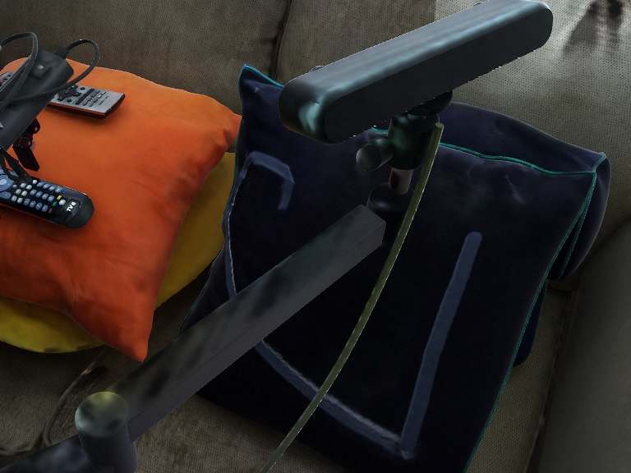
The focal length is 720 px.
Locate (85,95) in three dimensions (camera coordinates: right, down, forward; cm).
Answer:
(-31.0, -19.0, 96.9)

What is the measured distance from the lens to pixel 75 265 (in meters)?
0.854

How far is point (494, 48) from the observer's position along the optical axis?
0.391 metres

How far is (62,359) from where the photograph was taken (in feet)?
3.231

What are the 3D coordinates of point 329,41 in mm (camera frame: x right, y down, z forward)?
(21, -284, 1049)

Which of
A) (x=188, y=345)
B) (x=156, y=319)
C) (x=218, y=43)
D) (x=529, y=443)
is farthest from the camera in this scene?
(x=218, y=43)

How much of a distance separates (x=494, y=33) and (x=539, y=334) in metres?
0.746

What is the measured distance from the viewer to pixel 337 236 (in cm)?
42.8

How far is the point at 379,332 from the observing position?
773 mm

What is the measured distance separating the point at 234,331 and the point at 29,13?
3.357 feet

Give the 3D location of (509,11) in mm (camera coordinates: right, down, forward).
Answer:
(108, -125, 400)

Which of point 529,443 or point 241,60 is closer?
point 529,443

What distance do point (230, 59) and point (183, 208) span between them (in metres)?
0.305

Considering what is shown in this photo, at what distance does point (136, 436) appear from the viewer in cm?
34.9

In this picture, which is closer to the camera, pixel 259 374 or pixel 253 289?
pixel 253 289

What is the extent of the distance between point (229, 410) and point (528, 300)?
0.387 metres

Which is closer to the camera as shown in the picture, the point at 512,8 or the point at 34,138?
the point at 512,8

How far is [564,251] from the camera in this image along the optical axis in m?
0.872

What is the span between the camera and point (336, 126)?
1.123 feet

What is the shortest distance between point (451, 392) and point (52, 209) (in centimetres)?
49.6

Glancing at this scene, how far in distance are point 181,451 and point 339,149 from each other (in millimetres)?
407

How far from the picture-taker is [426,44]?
0.372 m

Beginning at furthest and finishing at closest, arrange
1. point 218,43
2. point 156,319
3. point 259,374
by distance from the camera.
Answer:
point 218,43
point 156,319
point 259,374
